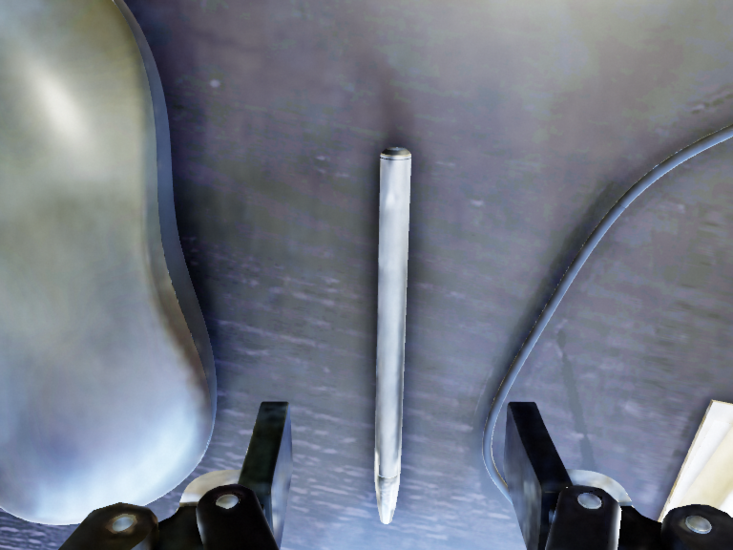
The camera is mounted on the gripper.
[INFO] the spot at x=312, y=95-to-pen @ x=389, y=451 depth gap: 3.1 cm
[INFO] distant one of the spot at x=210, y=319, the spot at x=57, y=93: the spot at x=210, y=319
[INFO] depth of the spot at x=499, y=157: 20.9 cm
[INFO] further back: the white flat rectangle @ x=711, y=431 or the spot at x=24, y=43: the white flat rectangle @ x=711, y=431
